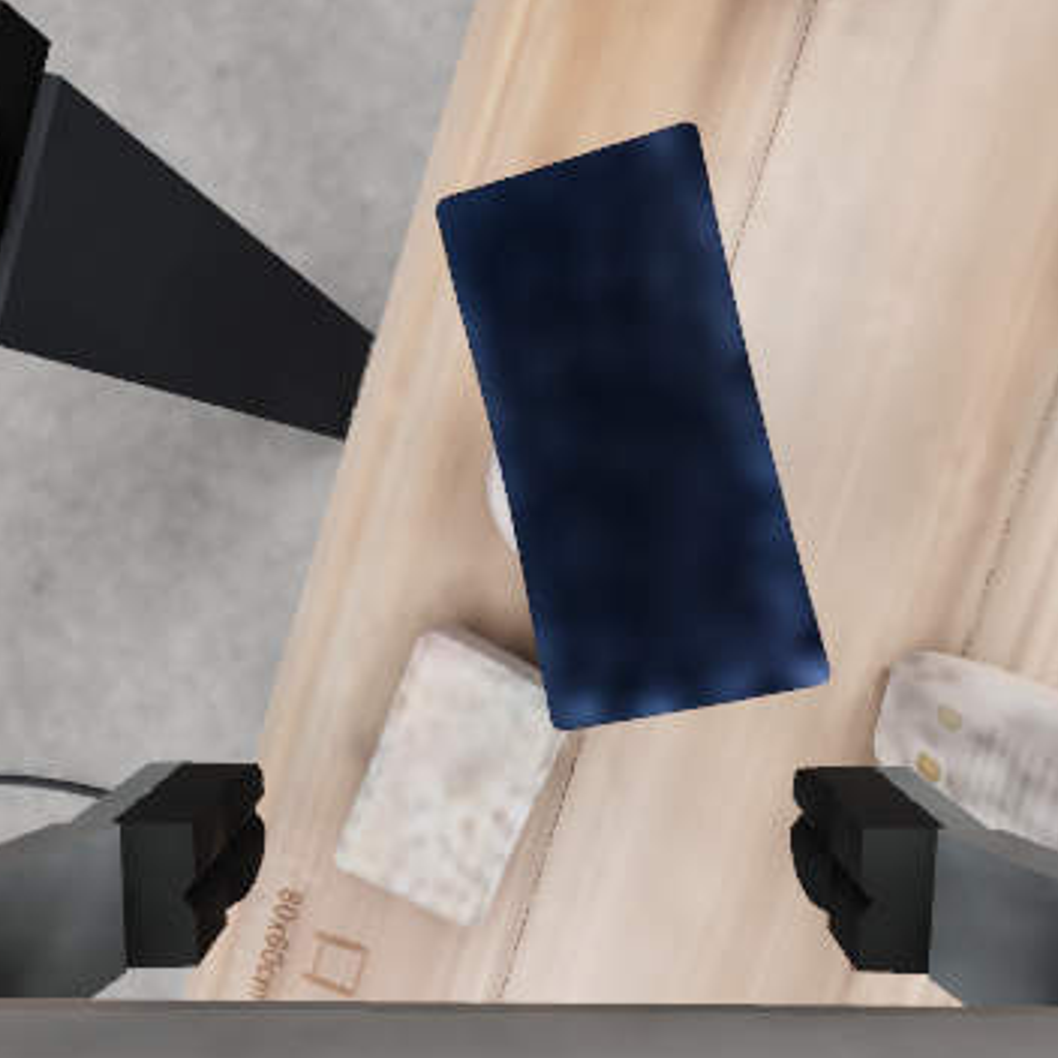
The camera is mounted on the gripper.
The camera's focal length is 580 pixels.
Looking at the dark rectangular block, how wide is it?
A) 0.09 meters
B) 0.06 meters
B

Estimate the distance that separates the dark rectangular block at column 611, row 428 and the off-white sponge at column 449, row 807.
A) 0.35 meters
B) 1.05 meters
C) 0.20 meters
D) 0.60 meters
C

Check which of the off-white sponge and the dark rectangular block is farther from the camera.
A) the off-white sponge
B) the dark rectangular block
A

